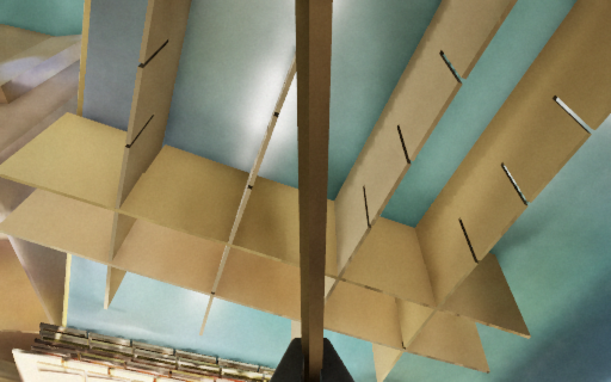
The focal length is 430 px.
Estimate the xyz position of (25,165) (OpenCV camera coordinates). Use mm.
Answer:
(-201, -18, 307)

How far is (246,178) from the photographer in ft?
1.270

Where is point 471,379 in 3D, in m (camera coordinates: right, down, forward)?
(0.217, 0.244, 0.556)

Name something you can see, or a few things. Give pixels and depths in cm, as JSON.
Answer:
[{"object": "long strip", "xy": [24, 356], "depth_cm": 52.2}, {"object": "brown cardboard panel", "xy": [316, 100], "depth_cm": 6.2}]

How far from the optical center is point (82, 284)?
504 mm

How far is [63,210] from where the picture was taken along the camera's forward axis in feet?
1.179

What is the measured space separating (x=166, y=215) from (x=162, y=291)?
22.0 cm

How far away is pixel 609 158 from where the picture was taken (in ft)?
1.190

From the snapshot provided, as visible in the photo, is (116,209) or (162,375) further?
(162,375)

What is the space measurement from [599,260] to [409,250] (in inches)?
8.04

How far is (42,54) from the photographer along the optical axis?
1.025 meters

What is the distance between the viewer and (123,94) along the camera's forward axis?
36.1 centimetres

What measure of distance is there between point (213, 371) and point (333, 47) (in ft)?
1.432

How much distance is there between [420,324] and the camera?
0.355 m

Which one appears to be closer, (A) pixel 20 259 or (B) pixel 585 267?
(B) pixel 585 267

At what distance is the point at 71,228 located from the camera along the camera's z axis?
348 millimetres

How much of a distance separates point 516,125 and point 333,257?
169 mm

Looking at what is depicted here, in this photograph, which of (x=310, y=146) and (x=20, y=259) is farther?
(x=20, y=259)
